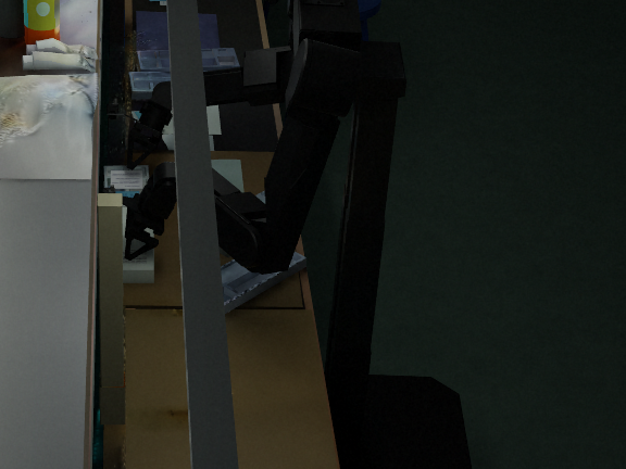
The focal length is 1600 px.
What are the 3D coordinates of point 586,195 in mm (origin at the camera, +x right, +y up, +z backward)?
(869, 123, -5095)

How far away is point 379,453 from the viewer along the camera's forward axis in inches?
142.24

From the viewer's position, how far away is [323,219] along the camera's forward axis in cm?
486.5

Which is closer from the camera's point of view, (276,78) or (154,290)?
(154,290)

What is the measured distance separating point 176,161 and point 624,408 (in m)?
2.471

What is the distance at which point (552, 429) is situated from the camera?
13.490 feet

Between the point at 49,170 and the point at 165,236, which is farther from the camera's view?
the point at 165,236

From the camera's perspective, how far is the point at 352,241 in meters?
3.191

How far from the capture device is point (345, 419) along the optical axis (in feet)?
11.292

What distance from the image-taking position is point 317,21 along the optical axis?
2.898 m

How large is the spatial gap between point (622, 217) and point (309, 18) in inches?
91.98

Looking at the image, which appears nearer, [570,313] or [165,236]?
[165,236]

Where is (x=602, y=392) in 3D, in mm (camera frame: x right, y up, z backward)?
(769, -420, -4255)

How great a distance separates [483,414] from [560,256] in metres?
0.817

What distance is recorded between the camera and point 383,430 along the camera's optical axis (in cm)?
368.0

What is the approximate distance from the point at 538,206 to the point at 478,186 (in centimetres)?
20.7

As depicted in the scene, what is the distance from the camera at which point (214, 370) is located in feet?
5.446
